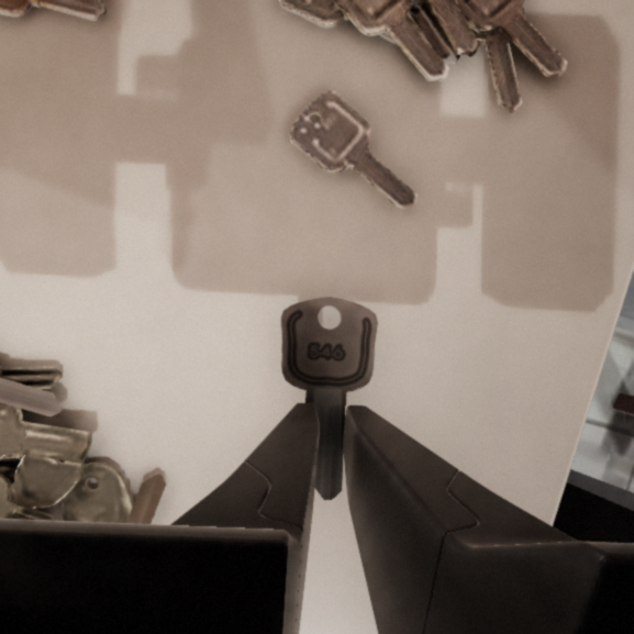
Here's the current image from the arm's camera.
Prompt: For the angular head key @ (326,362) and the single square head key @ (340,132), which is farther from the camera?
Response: single square head key

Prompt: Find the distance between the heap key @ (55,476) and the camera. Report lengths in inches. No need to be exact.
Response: 6

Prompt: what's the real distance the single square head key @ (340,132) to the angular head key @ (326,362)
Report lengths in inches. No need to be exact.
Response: 3

